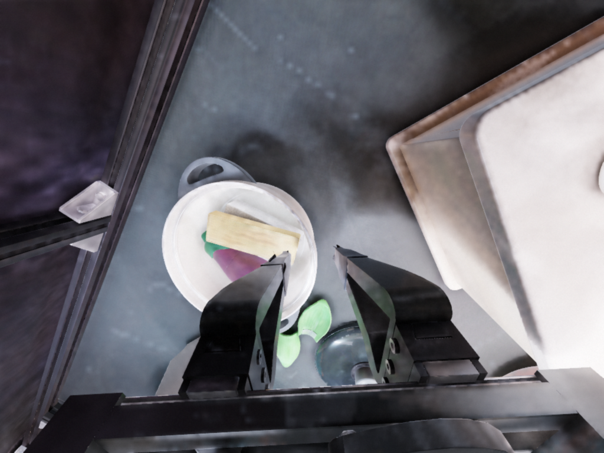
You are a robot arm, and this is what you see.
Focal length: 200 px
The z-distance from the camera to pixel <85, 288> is 23 centimetres.
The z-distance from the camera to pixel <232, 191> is 19 centimetres.
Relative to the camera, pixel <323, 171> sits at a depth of 18 centimetres.
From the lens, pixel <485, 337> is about 21 centimetres away.
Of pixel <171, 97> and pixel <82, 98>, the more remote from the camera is pixel <171, 97>.
